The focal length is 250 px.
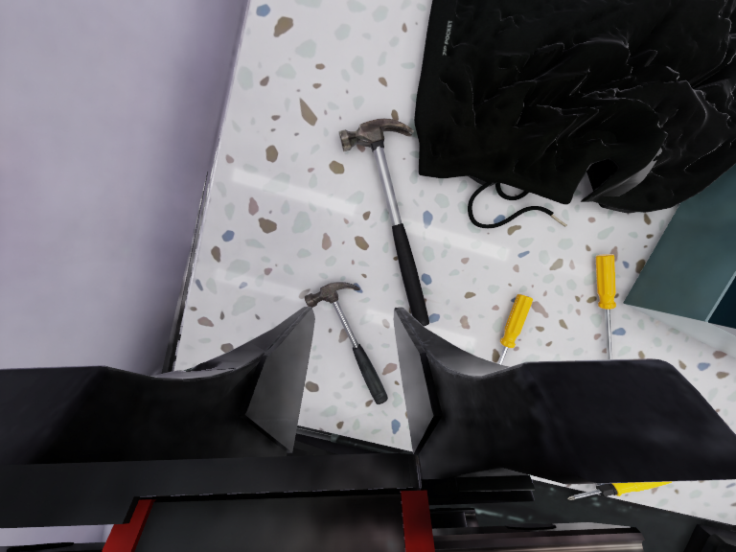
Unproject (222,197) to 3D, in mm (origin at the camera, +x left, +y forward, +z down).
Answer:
(170, 297, -91)

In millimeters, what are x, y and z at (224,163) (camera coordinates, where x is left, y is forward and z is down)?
(165, 292, -130)

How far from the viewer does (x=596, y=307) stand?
330mm

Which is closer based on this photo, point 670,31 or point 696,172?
point 670,31

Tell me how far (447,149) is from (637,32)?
20.1cm

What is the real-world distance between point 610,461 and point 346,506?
2.8 centimetres

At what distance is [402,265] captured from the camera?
0.300 m

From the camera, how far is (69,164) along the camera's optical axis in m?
0.184

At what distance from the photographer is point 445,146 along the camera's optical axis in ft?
0.926

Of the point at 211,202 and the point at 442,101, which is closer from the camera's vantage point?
the point at 442,101

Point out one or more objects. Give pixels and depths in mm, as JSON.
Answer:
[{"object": "yellow screwdriver", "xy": [523, 304], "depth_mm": 308}]

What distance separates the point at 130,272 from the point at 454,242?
1.175ft

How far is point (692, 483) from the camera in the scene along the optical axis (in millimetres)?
369

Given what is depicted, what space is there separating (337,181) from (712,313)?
401mm

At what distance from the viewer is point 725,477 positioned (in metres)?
0.025

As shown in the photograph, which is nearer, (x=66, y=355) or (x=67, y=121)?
(x=67, y=121)

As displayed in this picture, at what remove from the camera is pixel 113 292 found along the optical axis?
0.250 metres

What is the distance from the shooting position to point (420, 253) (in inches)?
12.33
